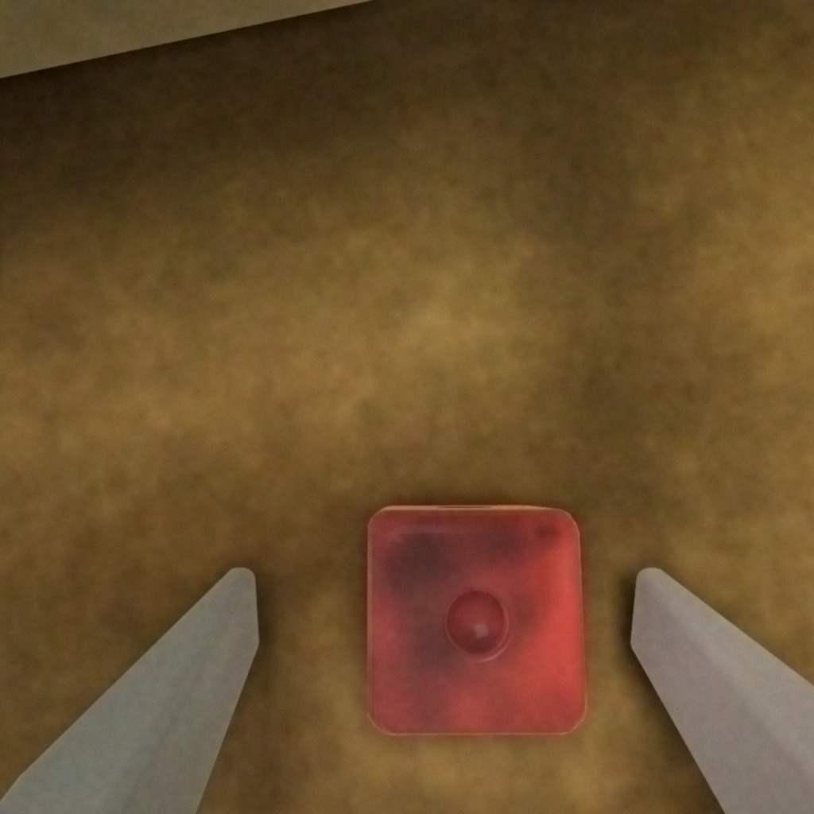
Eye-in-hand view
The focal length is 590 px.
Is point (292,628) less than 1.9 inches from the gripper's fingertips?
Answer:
Yes
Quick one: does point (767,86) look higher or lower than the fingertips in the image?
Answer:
Higher
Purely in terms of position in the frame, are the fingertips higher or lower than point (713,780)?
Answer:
Higher
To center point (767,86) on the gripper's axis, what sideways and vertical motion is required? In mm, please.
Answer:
right: 77, up: 102
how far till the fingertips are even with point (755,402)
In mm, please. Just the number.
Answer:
27
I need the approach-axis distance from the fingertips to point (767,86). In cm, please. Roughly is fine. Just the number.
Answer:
5
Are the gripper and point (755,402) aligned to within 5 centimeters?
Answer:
No
